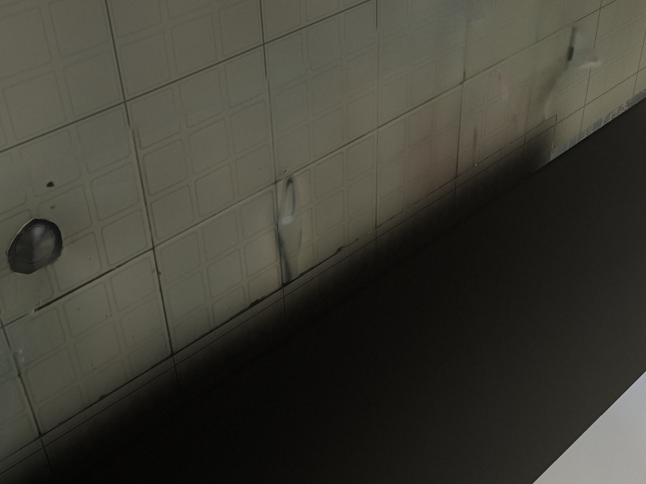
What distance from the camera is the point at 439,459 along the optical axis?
5.085 ft

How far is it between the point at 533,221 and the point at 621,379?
0.878m

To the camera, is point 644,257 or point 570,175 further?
point 644,257

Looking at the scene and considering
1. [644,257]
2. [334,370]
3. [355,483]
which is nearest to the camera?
[334,370]

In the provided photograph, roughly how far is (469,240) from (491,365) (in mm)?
338

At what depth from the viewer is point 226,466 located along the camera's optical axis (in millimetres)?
1089

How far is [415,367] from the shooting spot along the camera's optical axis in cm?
133.9

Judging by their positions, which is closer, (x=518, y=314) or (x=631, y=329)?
(x=518, y=314)

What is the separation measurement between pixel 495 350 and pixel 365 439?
330 mm

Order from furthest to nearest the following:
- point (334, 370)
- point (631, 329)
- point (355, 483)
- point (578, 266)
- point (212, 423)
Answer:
1. point (631, 329)
2. point (578, 266)
3. point (355, 483)
4. point (334, 370)
5. point (212, 423)

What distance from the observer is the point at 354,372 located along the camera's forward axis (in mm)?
1215

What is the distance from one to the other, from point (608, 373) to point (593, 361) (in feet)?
0.446

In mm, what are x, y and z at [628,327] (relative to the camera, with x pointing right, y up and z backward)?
(692, -193, -1995)

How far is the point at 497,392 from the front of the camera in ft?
5.279

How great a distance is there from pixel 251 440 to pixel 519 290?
23.44 inches

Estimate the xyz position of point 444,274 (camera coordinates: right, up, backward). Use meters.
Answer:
(0.177, -0.048, -1.281)

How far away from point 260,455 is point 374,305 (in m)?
0.248

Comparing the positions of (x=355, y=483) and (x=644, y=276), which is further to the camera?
(x=644, y=276)

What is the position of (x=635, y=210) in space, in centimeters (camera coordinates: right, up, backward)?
(61.0, 6.1, -172.1)

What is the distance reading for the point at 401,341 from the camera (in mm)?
1274

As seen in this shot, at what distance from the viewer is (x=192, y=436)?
1.016 meters

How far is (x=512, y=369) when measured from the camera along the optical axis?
1.614m

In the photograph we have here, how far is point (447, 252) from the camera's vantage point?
1.260m
